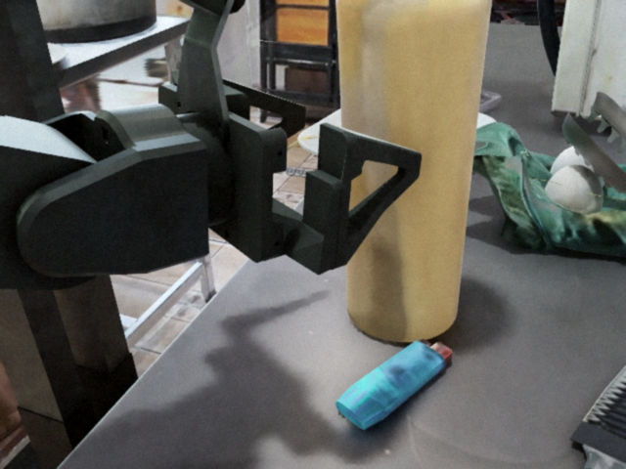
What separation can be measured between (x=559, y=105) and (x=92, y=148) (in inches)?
22.80

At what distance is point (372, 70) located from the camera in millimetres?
340

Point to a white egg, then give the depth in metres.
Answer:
[569, 198], 0.494 metres

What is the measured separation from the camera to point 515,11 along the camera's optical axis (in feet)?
5.723

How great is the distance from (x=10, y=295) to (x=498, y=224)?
0.540 meters

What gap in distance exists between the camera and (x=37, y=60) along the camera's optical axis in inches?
27.11

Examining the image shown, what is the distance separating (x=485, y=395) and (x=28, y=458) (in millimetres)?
1098

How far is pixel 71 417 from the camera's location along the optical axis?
0.832 m

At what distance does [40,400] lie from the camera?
2.679 feet

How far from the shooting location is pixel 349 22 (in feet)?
1.107

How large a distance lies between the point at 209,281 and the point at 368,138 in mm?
1758

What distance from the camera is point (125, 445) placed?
14.48 inches

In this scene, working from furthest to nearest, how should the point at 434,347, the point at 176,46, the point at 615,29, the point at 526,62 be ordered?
the point at 176,46 > the point at 526,62 > the point at 615,29 > the point at 434,347

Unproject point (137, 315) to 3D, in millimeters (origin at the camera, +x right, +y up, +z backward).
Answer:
(-546, -251, -1975)

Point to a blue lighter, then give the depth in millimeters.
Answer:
[394,386], 382 millimeters

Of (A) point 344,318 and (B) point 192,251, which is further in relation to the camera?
(A) point 344,318

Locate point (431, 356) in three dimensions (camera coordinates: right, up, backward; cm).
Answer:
(7.6, -7.7, -40.4)

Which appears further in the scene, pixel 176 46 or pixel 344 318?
pixel 176 46

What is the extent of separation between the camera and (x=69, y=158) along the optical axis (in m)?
0.246
